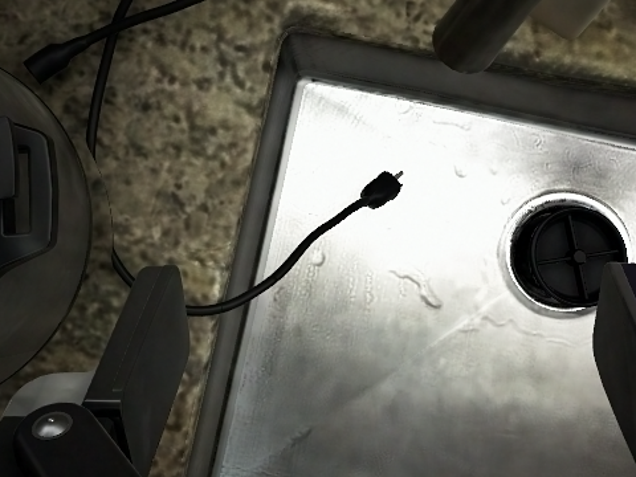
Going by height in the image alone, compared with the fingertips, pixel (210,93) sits higher.
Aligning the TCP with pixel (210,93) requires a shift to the left.
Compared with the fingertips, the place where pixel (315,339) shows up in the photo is lower.
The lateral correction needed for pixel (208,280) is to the left.
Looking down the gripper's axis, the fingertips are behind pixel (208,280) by 13.1 in.
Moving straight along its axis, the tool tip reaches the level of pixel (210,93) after 16.1 in.
